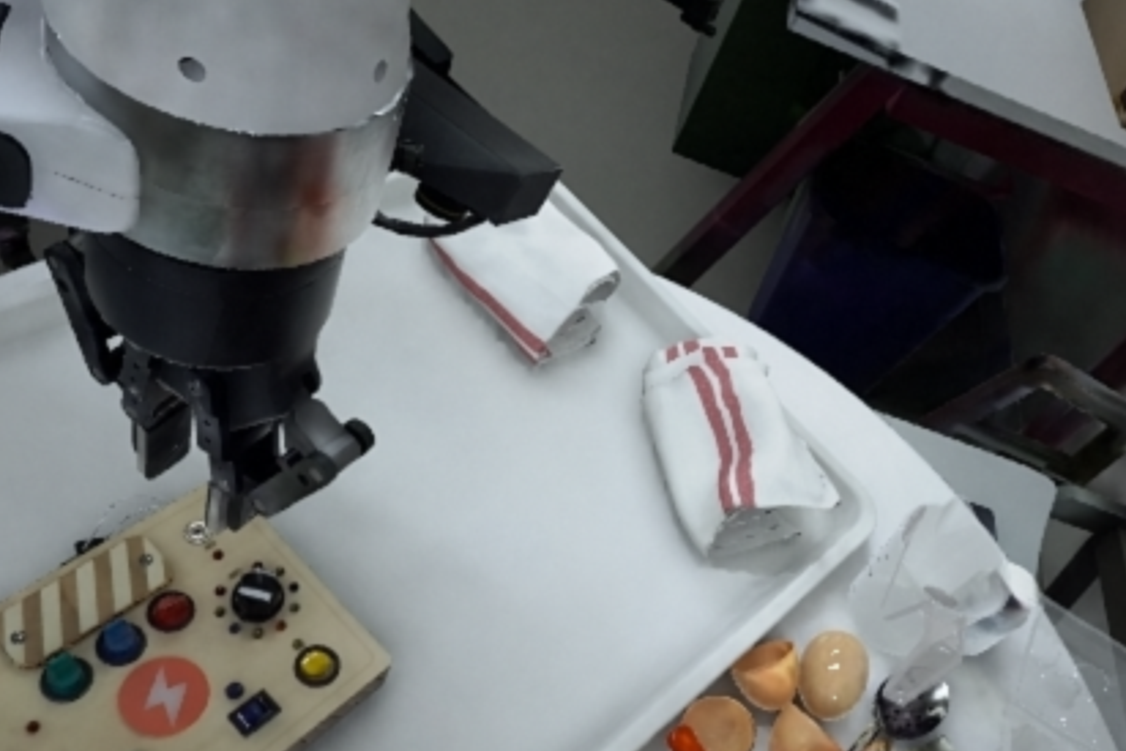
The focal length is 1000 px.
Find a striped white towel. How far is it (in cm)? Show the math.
Pixel: (722, 402)
Opposite edges: (671, 347), (777, 540)
Apparent span = sqrt((777 - 671)^2 + (540 - 347)^2) = 220 px
True span: about 16.2 cm
Depth = focal length * true span / apparent span = 1000 * 16.2 / 220 = 73.6 cm
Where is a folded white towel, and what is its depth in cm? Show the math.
Pixel: (528, 255)
Opposite edges: (488, 310), (579, 229)
Apparent span = sqrt((579 - 488)^2 + (310 - 229)^2) = 122 px
True span: about 9.3 cm
Depth = focal length * true span / apparent span = 1000 * 9.3 / 122 = 76.2 cm
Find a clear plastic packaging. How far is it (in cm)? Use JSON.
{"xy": [1075, 670], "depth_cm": 71.4}
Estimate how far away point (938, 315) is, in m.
1.72
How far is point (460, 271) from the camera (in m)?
0.75
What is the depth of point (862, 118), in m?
1.33
